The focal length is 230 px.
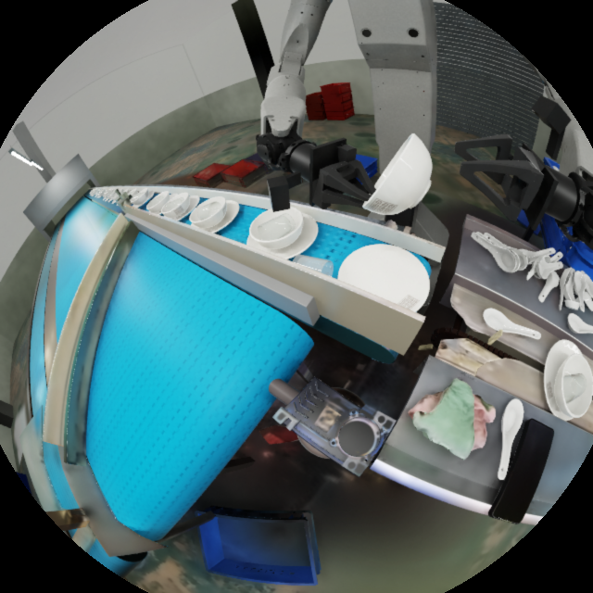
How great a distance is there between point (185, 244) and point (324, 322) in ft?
1.13

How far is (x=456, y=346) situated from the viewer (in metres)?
0.32

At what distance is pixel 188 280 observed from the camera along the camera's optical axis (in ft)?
1.64

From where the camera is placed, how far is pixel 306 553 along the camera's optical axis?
0.60 m

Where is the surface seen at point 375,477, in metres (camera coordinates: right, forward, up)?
(0.373, 0.791, -0.852)

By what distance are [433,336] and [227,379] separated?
396mm

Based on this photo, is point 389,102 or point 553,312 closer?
point 553,312

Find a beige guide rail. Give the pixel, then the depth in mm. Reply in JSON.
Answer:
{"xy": [327, 291], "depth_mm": 281}

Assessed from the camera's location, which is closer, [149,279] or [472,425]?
[472,425]

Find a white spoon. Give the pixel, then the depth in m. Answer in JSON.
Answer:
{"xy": [494, 316], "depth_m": 0.310}

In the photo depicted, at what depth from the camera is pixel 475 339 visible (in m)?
0.33

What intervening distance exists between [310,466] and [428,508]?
25.68 inches

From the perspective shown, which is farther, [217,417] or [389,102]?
[389,102]

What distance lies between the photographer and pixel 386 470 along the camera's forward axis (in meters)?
0.22

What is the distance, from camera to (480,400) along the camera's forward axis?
0.23 metres

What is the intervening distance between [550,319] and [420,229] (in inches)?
33.39

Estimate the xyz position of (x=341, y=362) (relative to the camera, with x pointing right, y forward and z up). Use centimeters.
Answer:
(23.8, 115.9, -35.1)

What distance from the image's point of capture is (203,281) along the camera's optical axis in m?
0.49

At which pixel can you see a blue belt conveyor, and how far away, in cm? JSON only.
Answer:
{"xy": [175, 410], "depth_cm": 33.1}

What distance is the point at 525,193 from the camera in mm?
120
